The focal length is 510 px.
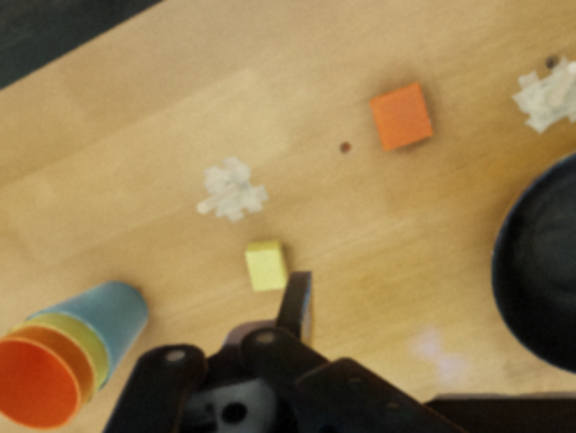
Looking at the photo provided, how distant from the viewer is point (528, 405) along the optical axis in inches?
3.34

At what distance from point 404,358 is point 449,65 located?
24.6cm

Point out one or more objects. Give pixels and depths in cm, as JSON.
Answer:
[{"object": "orange block", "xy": [393, 124], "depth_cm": 35.7}, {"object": "yellow cup", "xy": [92, 351], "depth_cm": 38.3}, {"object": "orange cup", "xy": [17, 372], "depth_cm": 40.5}, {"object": "blue cup", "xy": [121, 326], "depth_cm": 42.4}, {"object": "yellow block", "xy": [261, 254], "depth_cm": 40.9}]

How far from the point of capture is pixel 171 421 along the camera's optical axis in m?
0.088

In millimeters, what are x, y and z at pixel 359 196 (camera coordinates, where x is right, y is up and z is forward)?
(58, 15, 406)

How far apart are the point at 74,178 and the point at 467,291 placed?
34.5 centimetres

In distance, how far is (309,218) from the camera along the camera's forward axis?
0.420 m

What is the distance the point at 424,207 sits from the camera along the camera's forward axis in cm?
39.6

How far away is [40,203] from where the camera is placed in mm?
473

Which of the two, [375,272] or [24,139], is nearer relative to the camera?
[375,272]

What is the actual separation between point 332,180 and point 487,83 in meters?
0.135

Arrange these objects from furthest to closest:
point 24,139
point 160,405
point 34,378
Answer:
point 24,139 → point 34,378 → point 160,405

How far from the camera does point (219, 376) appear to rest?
10.8 centimetres

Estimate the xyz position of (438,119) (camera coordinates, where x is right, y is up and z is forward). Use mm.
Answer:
(113, 72, 375)

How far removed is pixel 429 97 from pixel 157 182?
0.231 m

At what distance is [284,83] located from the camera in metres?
0.395

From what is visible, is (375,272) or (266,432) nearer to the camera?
(266,432)

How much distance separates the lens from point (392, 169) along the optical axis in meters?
0.394
